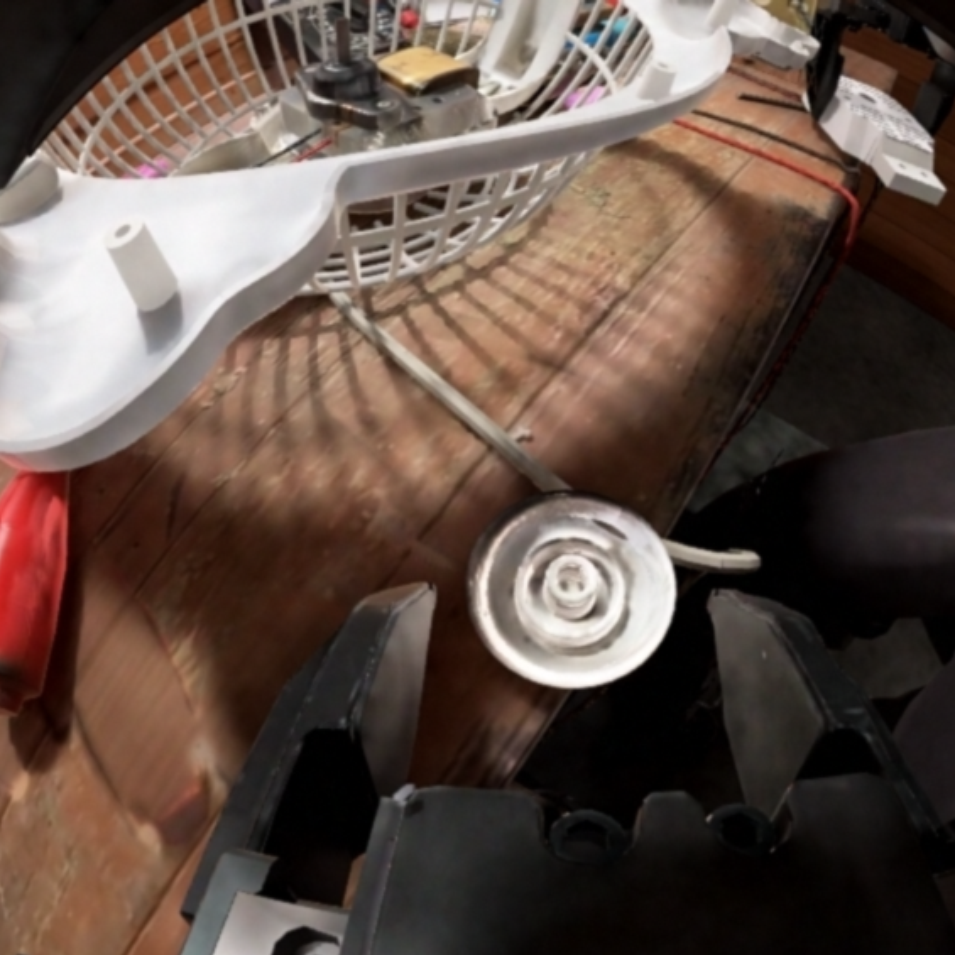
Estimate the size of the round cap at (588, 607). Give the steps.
Physical span ≈ 4.6 cm
Opposite edges: (496, 515), (642, 660)
Span in the image = √((642 - 496)² + (660 - 515)²) = 206 px
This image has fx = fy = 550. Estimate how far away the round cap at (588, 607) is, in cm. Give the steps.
Depth = focal length · physical span / span in the image = 550 · 4.6 / 206 = 12.3 cm
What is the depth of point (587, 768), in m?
0.73
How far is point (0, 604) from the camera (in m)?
0.09
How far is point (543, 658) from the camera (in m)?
0.12
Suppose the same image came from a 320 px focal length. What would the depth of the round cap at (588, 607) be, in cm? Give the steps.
Depth = focal length · physical span / span in the image = 320 · 4.6 / 206 = 7.1 cm
